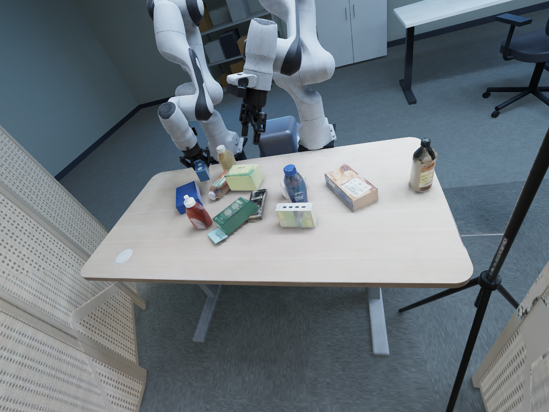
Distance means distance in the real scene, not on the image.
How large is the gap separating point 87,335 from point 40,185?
2.734 ft

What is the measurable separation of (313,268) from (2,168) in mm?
1455

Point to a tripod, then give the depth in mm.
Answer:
[488, 281], 709 mm

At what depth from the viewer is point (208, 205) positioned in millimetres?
1191

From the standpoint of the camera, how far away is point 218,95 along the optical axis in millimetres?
1199

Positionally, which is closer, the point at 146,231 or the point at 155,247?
the point at 155,247

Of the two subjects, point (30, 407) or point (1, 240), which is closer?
point (30, 407)

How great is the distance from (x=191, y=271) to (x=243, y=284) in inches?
8.10

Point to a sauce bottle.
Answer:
[423, 182]

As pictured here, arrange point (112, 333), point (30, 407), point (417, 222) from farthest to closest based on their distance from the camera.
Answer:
point (112, 333)
point (30, 407)
point (417, 222)

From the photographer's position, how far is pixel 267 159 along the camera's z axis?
1.335 metres

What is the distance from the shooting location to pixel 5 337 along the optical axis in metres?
0.892

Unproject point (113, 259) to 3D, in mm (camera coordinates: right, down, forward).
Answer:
(-653, 219, 1100)

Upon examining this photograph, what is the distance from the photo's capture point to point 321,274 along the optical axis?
788mm

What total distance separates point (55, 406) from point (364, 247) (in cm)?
121.7

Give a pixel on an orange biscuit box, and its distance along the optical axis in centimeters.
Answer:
[345, 181], 97.8 centimeters

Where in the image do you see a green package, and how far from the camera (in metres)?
[228, 223], 0.991 metres

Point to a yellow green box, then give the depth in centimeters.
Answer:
(249, 178), 112.4 centimeters

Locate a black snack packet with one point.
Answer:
(262, 196)

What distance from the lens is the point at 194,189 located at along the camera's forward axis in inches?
48.22

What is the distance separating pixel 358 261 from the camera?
78.5cm

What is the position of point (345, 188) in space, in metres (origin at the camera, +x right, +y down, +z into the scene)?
(0.250, -0.061, 0.950)

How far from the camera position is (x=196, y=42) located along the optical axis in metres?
1.150
